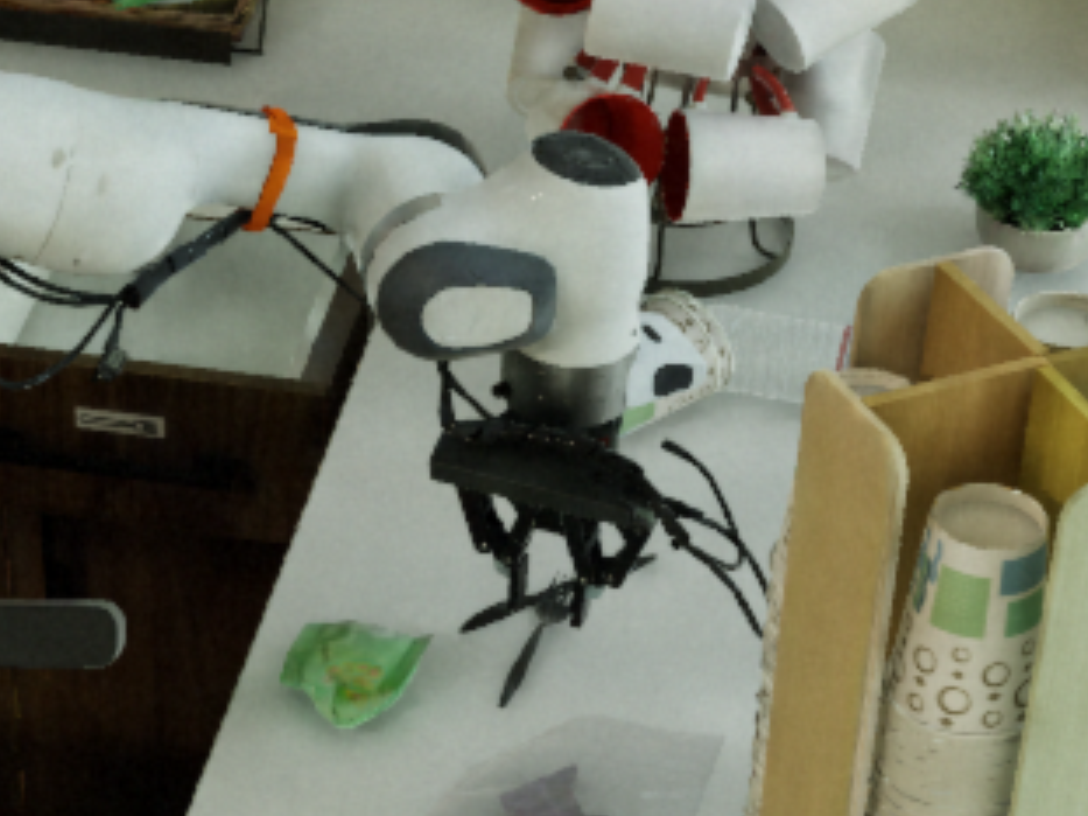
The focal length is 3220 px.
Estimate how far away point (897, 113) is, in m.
2.826
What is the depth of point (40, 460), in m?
2.598
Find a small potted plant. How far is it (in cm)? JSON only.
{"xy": [1044, 176], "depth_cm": 254.4}
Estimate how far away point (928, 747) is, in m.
1.695
